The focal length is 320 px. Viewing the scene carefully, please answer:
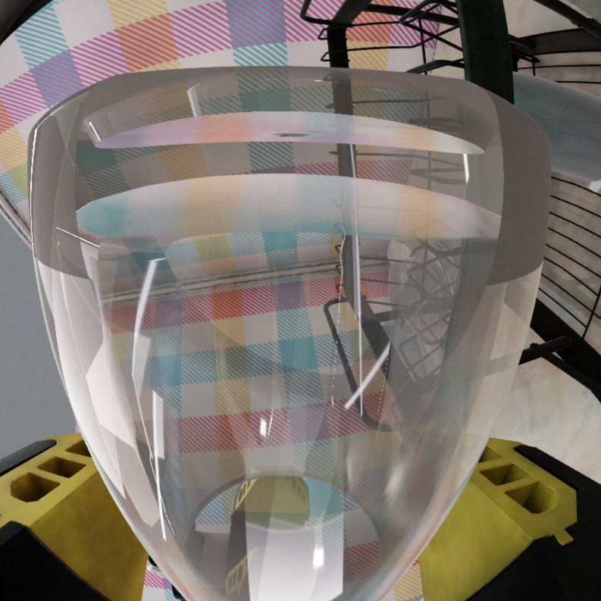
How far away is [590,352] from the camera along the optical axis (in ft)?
0.696

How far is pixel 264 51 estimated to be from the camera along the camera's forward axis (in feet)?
1.326

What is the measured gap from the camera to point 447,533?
56 millimetres

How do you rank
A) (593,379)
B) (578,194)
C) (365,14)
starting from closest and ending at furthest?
(593,379) → (578,194) → (365,14)

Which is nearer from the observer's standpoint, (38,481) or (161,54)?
(38,481)

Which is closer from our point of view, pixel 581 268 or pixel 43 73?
pixel 581 268

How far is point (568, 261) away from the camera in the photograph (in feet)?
0.866

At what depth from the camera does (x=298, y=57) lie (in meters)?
0.420

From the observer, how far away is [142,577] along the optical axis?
0.058m

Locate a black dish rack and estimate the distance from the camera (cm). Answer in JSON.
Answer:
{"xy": [477, 23], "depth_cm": 6.3}

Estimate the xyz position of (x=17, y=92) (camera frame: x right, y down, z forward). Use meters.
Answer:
(-0.493, -0.380, 0.314)

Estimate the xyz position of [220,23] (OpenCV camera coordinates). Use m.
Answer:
(-0.115, -0.429, 0.348)

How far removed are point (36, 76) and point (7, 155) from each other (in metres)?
0.197

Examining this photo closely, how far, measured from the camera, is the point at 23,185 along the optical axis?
18.68 inches

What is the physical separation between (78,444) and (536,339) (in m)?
0.455

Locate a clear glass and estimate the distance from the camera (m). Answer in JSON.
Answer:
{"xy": [224, 327], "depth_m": 0.082}

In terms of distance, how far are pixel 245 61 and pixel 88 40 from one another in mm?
268

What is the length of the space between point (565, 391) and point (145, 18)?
0.767 metres

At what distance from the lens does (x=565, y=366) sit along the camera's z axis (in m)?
0.198
